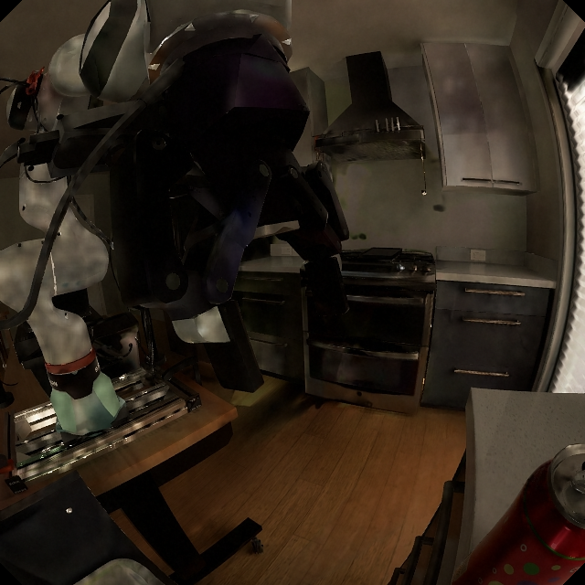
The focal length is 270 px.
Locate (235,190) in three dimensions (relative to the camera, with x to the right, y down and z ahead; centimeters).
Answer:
(-2.4, -4.3, 10.9)

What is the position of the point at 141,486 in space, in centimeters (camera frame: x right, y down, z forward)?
(-32.1, 41.2, 41.7)

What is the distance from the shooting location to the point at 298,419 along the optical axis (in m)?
1.591

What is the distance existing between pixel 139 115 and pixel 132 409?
0.620 meters

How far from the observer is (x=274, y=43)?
0.100 m

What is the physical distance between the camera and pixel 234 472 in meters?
1.160

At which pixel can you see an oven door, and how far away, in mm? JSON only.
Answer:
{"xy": [336, 362], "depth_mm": 1584}

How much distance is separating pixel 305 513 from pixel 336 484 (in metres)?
0.217

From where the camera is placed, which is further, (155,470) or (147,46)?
(155,470)

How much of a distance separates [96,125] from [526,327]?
168.2 centimetres

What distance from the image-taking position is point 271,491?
3.416 feet

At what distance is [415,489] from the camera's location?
95.0cm

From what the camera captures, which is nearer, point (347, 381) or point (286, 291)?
point (347, 381)

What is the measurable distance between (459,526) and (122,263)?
39.9 centimetres

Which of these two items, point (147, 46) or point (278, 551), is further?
point (278, 551)

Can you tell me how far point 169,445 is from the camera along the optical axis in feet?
1.509

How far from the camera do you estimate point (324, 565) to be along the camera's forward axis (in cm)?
64.7

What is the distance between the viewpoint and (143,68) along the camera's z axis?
0.140 metres

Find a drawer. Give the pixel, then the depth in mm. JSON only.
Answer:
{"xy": [490, 349], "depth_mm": 1196}
